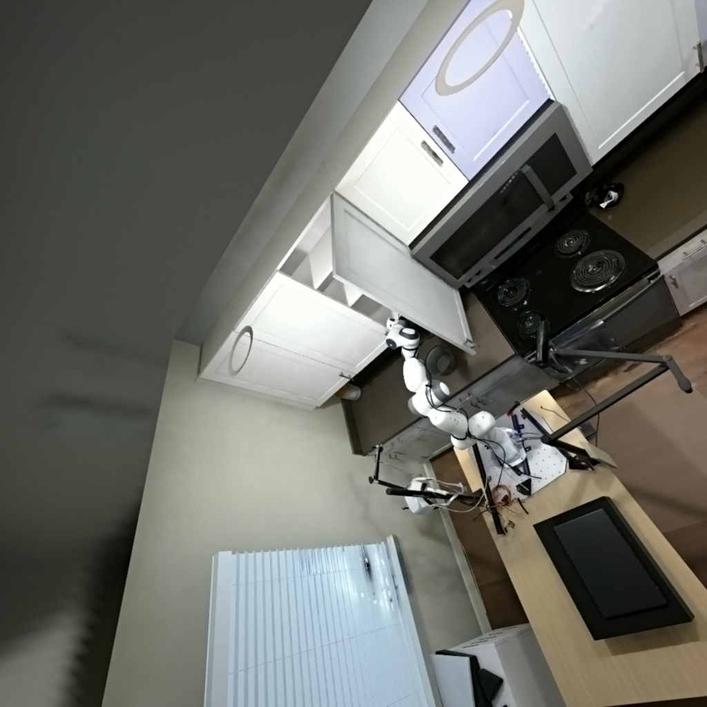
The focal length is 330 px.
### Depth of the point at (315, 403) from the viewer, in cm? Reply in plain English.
Somewhere near 252 centimetres.

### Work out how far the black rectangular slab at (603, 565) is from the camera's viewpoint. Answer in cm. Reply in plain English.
I'd estimate 137 centimetres.

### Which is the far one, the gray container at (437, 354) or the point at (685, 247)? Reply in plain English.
The gray container at (437, 354).

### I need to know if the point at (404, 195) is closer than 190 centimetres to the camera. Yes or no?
yes

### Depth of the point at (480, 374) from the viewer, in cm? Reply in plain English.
Estimated at 210 centimetres.

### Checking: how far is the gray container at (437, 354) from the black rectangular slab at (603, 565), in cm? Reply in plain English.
Roughly 139 centimetres in a straight line.

